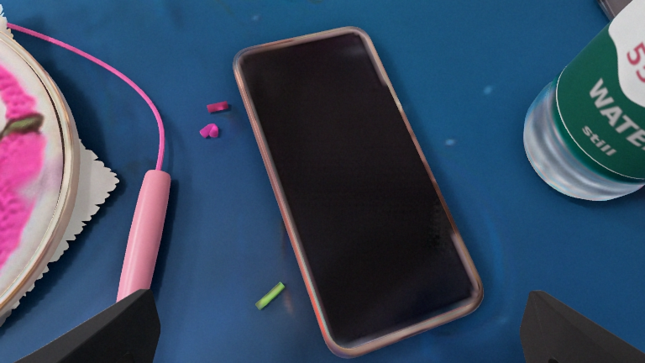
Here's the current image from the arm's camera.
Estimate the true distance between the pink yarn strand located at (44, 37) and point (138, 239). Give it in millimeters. Around 127 millimeters, point to point.
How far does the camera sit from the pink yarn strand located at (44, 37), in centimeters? Around 24.2 centimeters.
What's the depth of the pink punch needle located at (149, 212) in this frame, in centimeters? About 20.6 centimeters from the camera.
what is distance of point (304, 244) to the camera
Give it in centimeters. 21.2 centimeters.
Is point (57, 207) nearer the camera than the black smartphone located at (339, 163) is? Yep
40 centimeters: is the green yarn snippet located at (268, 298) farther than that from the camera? Nope
